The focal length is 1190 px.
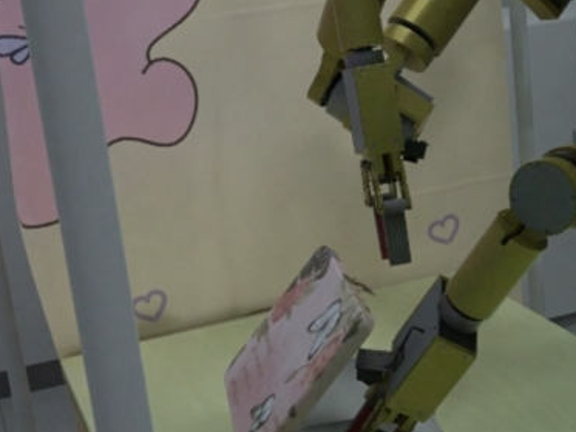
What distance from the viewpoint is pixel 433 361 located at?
3.351 feet

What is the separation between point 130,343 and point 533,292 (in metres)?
1.44

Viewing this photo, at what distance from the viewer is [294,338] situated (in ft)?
3.75

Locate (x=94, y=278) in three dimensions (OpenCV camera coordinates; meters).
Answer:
(-0.080, 0.026, 0.495)

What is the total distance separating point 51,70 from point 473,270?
1.936 feet

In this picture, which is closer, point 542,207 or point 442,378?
point 542,207

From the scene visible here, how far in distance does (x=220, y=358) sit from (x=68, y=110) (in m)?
1.09

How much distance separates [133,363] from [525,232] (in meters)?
0.53

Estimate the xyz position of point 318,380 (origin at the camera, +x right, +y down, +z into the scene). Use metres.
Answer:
(0.027, 0.143, 1.032)

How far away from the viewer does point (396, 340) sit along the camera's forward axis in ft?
3.68

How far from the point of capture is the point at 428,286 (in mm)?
1718

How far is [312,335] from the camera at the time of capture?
110.4 cm

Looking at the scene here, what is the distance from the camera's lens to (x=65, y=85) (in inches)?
18.69

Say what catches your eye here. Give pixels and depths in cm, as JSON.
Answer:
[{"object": "pink floral butterfly box", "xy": [291, 378], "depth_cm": 108.3}]

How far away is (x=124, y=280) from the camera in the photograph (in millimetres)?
504

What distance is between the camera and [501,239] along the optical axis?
0.97m

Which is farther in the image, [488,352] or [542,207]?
[488,352]

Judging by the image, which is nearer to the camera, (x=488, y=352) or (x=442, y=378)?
(x=442, y=378)
